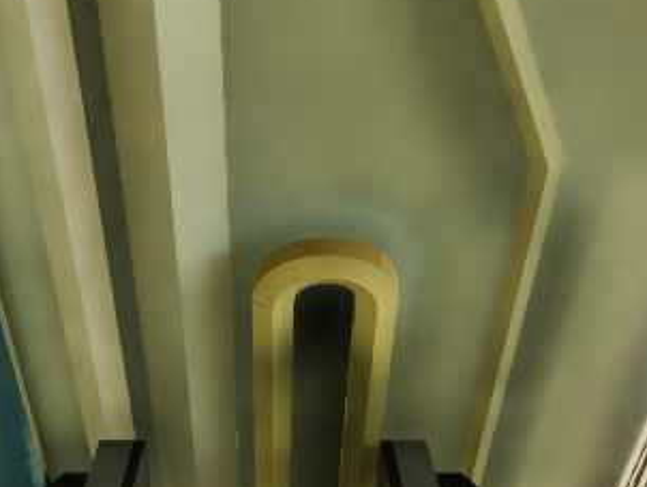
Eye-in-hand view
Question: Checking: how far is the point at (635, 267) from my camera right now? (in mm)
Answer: approx. 161 millimetres

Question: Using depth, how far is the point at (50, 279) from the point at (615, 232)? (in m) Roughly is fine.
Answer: approx. 0.07 metres

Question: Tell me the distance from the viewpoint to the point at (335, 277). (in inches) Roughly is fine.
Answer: approx. 6 inches

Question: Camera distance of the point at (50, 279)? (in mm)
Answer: approx. 159 millimetres

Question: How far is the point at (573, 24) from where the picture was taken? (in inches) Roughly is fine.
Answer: approx. 5 inches

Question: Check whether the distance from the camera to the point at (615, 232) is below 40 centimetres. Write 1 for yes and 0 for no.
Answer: 1

